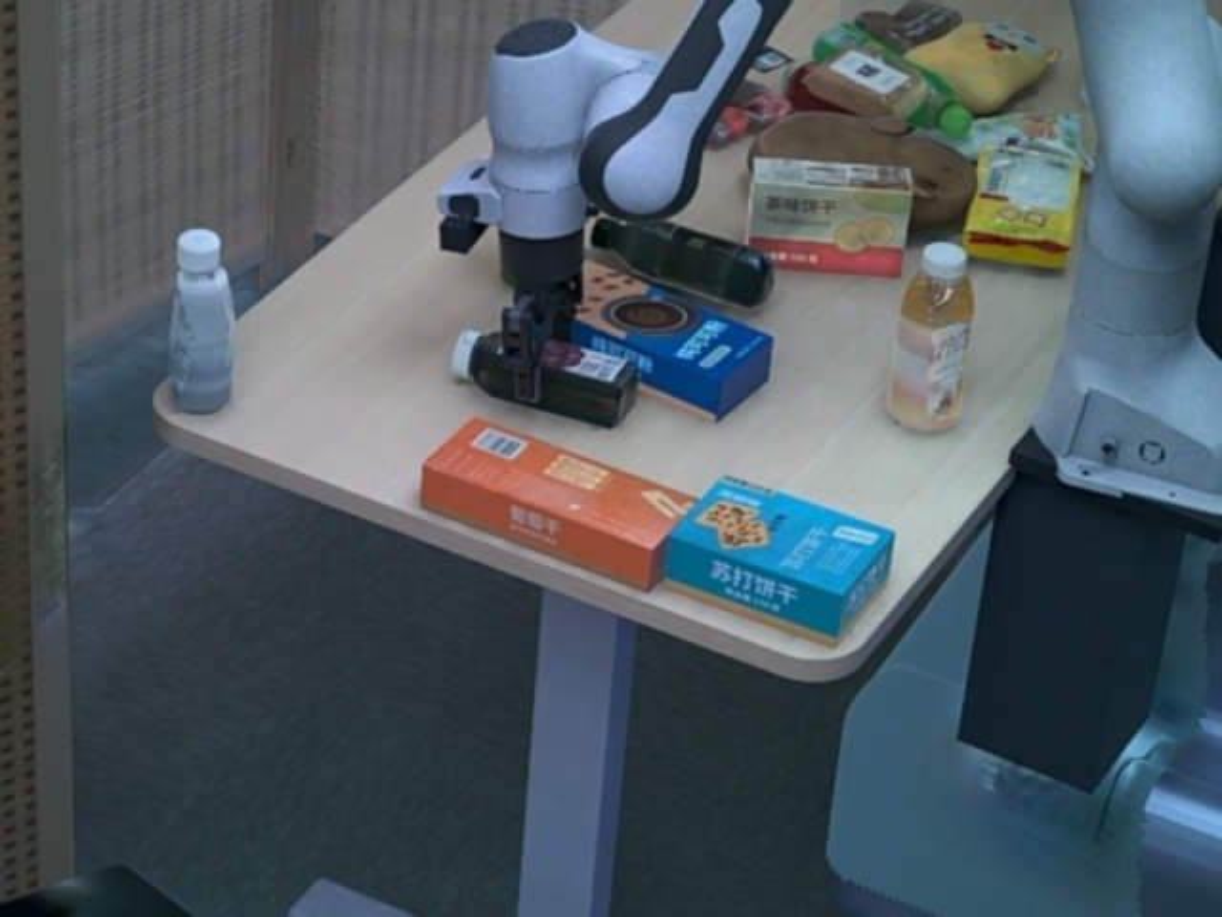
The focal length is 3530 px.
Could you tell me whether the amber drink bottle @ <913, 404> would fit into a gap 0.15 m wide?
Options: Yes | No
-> Yes
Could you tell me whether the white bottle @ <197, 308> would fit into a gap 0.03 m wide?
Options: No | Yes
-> No
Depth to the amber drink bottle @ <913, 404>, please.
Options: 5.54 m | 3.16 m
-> 3.16 m
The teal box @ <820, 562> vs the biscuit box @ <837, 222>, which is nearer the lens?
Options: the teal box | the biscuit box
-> the teal box
